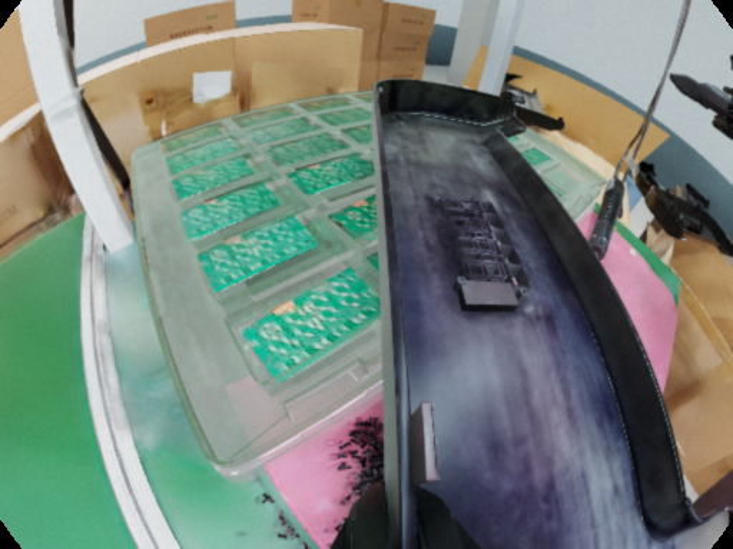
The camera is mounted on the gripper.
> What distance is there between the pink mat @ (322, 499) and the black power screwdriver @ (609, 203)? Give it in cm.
approx. 53.7 centimeters
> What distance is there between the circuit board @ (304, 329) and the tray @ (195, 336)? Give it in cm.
approx. 7.1 centimeters
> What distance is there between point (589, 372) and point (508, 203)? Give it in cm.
approx. 13.9 centimeters
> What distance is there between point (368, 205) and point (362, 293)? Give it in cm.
approx. 10.3 centimeters
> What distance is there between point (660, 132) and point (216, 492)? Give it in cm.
approx. 145.1 centimeters
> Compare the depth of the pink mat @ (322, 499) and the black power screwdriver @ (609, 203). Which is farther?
the black power screwdriver
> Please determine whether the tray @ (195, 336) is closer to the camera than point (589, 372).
no
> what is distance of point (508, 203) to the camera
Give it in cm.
approx. 21.1 centimeters
